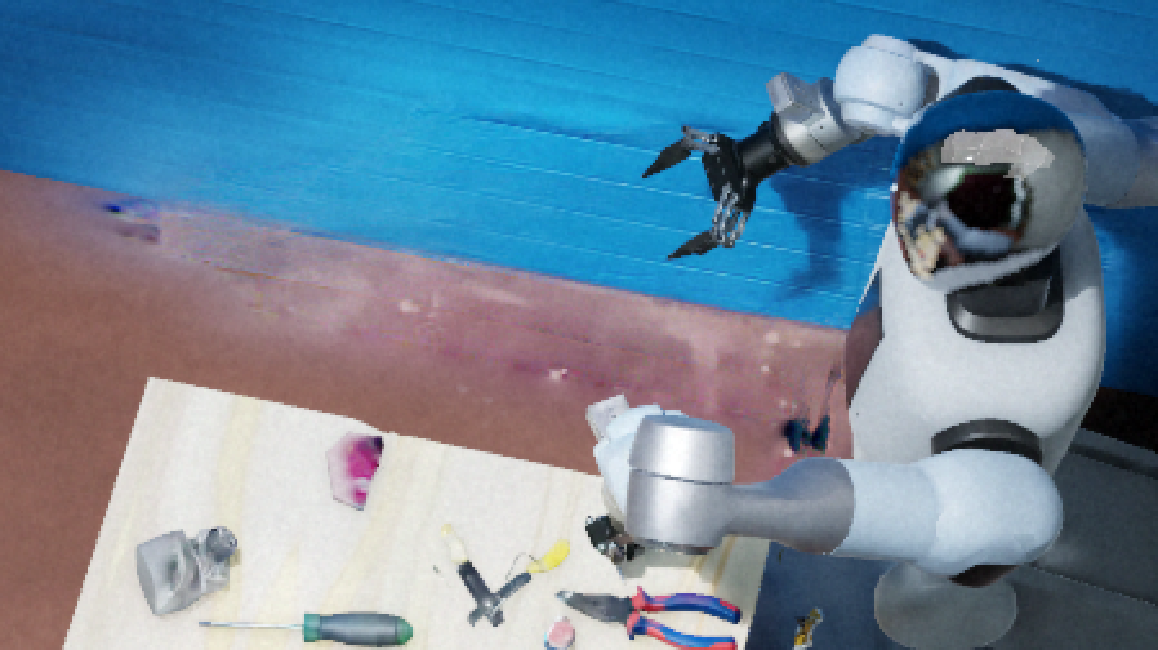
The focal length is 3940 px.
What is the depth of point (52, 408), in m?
4.84
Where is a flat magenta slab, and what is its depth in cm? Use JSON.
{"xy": [354, 468], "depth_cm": 420.6}
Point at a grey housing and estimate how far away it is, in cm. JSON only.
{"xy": [171, 563], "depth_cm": 408.9}
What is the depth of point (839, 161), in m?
4.50
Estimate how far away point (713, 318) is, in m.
4.88
